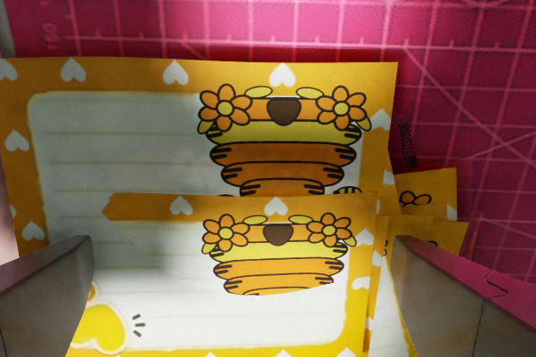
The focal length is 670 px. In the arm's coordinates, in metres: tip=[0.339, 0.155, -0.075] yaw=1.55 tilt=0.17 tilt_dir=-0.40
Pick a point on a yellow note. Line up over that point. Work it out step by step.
Yellow note: pixel (142, 323)
Going straight down, the gripper lands at: (244, 231)
Error right in the image ≈ -0.029 m
Error up in the image ≈ -0.032 m
Image right, in the arm's axes = (cos(yaw), sin(yaw)) = (cos(1.55), sin(1.55)) = (0.021, 1.000)
Image up, in the arm's axes = (-sin(yaw), cos(yaw)) = (-1.000, 0.021)
Move = error right · image right + error up · image up = -0.029 · (0.021, 1.000) + (-0.032) · (-1.000, 0.021) = (0.031, -0.030) m
New position = tip + move = (0.339, 0.155) + (0.031, -0.030) = (0.370, 0.125) m
Distance to move = √(0.031² + (-0.030)²) = 0.043 m
Lined up to begin with (within 0.02 m)? 0.043 ≥ 0.02, so no
